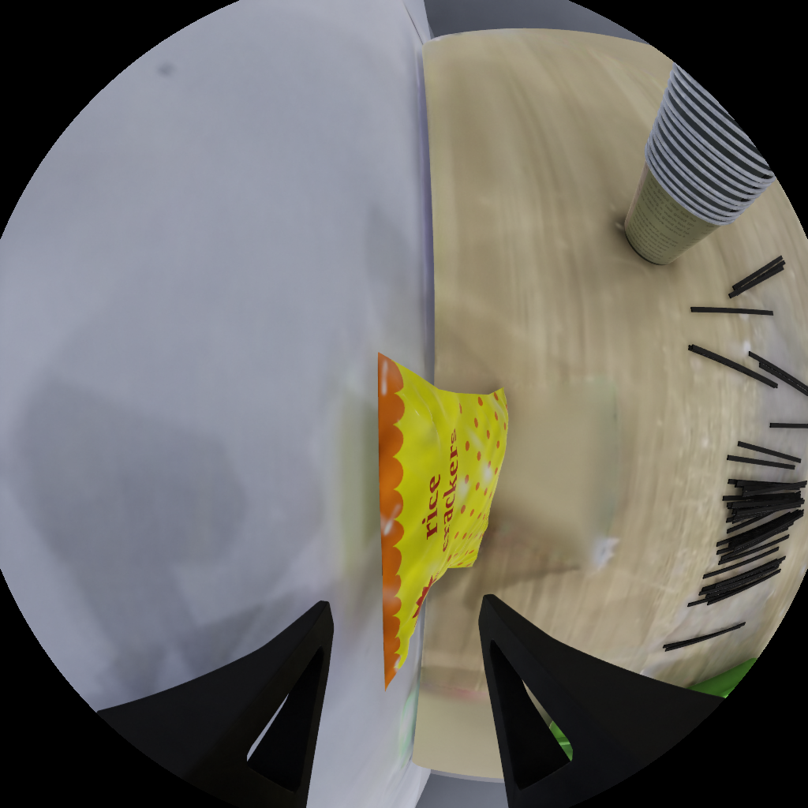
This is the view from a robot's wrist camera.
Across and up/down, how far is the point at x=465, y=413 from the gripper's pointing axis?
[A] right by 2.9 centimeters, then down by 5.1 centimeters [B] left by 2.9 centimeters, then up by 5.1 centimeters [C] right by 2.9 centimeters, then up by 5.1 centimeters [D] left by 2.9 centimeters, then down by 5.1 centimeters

[C] right by 2.9 centimeters, then up by 5.1 centimeters

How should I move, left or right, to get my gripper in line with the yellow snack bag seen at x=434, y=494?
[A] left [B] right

[B] right

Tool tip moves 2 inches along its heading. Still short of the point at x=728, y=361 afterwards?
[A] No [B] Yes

[B] Yes

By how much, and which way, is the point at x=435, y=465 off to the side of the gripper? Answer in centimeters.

Right by 1.1 centimeters

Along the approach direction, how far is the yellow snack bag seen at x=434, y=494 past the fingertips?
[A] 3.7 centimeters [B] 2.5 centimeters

[A] 3.7 centimeters

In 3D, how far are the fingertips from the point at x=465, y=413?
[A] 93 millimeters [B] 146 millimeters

[A] 93 millimeters

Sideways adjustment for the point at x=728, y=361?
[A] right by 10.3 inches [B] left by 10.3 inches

[A] right by 10.3 inches

